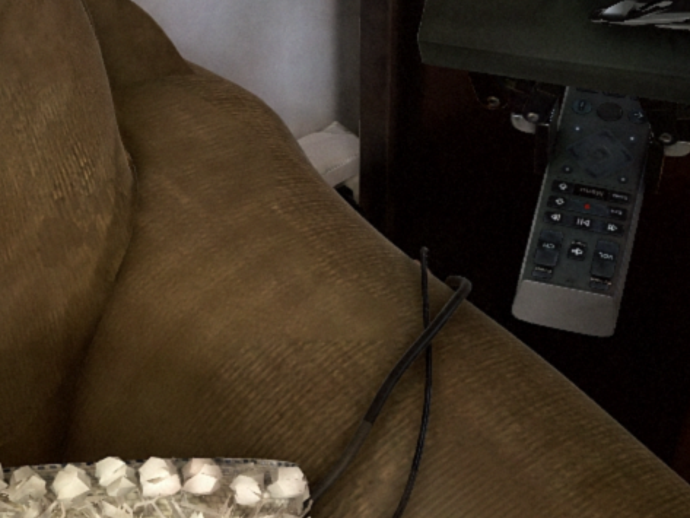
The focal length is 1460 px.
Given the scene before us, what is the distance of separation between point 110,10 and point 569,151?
0.952 ft

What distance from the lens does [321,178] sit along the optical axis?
830mm

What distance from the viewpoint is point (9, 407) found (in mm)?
707

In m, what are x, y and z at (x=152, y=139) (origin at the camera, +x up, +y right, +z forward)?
(0.065, -0.105, 0.798)

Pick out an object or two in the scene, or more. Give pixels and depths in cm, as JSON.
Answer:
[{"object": "black cable", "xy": [419, 346], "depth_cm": 69.2}]

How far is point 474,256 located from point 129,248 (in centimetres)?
54.1

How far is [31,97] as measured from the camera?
2.330 ft

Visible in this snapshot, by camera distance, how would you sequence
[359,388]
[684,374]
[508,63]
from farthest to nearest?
1. [684,374]
2. [359,388]
3. [508,63]

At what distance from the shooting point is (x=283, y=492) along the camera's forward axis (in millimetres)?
610

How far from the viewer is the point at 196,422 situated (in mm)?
696

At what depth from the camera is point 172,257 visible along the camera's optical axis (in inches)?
29.21

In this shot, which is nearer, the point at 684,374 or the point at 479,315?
the point at 479,315

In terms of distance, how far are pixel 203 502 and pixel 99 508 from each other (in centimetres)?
4.5

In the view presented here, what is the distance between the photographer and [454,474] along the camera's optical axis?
0.652 m

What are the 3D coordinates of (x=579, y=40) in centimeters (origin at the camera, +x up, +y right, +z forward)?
(7.6, 8.1, 50.5)

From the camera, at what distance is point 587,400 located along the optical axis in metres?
0.719

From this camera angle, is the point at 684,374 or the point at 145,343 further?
the point at 684,374

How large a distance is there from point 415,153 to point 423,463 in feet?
2.006
